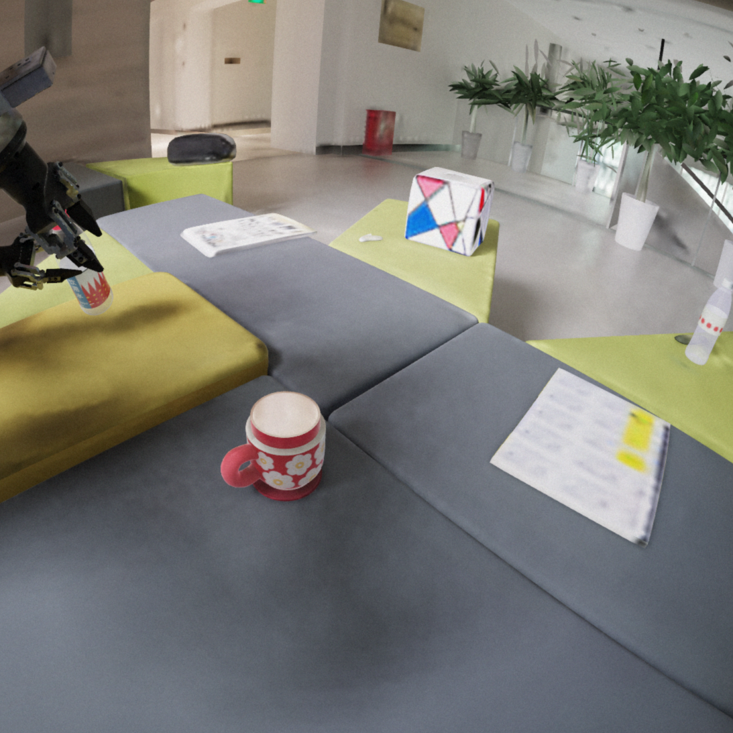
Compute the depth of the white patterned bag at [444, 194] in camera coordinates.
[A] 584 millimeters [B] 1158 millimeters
B

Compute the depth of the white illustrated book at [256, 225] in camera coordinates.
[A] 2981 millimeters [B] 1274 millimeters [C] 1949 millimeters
B

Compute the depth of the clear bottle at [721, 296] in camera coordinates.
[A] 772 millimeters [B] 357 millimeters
A

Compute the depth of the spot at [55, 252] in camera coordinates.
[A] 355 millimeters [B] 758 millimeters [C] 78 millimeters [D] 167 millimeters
A

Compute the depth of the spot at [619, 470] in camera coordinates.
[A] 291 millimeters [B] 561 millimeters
B

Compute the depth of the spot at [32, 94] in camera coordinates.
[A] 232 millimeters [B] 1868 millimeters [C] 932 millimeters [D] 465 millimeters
A

